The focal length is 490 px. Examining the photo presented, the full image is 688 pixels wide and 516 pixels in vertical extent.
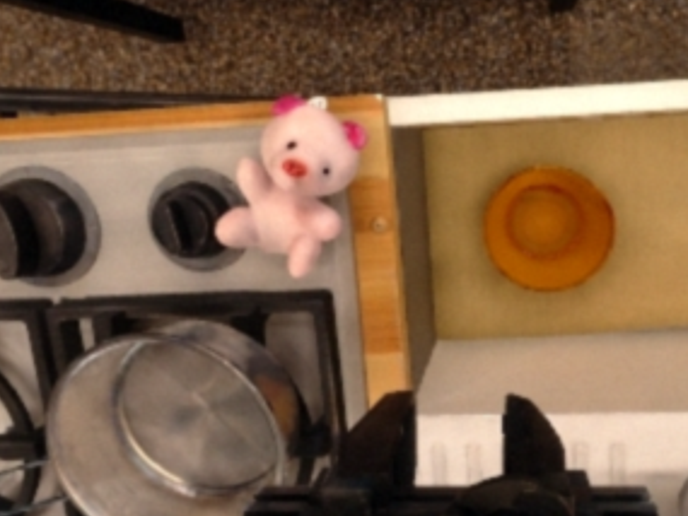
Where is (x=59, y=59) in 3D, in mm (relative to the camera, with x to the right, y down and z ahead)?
(-417, -328, 910)

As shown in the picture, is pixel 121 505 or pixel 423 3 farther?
pixel 423 3

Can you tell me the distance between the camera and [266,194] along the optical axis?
21.6 cm

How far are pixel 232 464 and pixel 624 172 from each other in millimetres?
264

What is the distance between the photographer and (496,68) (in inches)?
26.26

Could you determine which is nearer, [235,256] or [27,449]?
[235,256]

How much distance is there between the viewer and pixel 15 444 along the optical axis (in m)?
0.30

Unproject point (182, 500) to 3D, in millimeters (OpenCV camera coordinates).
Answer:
(-62, 106, 261)

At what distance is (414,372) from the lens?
27.2cm

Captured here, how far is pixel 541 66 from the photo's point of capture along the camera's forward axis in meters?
0.64

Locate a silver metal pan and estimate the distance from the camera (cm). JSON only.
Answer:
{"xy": [170, 483], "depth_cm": 26.7}

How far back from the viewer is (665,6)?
21.98 inches

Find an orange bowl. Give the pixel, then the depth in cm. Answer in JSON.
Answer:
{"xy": [551, 251], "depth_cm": 29.5}

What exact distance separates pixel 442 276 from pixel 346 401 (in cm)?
11.2

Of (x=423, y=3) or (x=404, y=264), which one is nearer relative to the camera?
(x=404, y=264)

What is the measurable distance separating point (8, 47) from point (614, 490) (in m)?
1.08

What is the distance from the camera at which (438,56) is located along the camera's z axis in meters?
0.69

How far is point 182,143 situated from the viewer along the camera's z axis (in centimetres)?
24.8

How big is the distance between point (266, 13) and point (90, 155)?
0.60 m

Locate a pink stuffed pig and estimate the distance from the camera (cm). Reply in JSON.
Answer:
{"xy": [293, 220], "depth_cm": 21.2}
